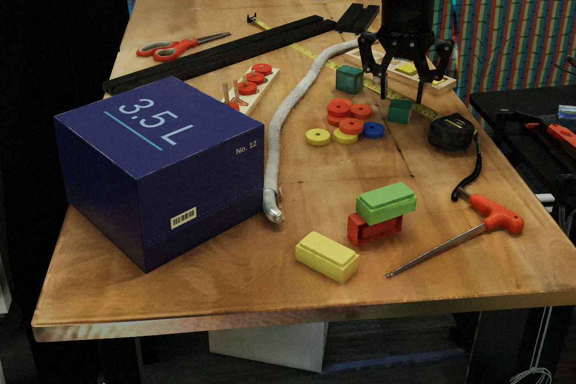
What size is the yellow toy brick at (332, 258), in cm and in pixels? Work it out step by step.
True span ~ 6.8 cm
Edge pixels: (299, 241), (355, 271)
Span in pixels = sqrt((355 - 299)**2 + (271 - 241)**2) = 64 px
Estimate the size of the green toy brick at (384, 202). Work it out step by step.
True span ~ 6.8 cm
Edge pixels: (357, 212), (413, 193)
Span in pixels = sqrt((413 - 357)**2 + (212 - 193)**2) = 59 px
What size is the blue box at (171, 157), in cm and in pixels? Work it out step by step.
True span ~ 24.0 cm
Edge pixels: (76, 190), (264, 126)
Span in pixels = sqrt((264 - 76)**2 + (190 - 126)**2) = 199 px
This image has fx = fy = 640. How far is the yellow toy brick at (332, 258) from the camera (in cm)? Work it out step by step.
Distance from the camera = focal length * true span / span in pixels = 640 * 6.8 / 64 = 68.0 cm
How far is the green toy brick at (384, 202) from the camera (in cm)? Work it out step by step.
Distance from the camera = focal length * true span / span in pixels = 640 * 6.8 / 59 = 73.8 cm
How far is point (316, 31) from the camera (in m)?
1.330
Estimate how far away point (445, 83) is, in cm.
108.9
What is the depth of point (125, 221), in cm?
69.7
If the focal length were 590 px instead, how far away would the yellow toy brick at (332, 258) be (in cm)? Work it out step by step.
Distance from the camera = focal length * true span / span in pixels = 590 * 6.8 / 64 = 62.7 cm
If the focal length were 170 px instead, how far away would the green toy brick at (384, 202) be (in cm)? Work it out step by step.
Distance from the camera = focal length * true span / span in pixels = 170 * 6.8 / 59 = 19.6 cm
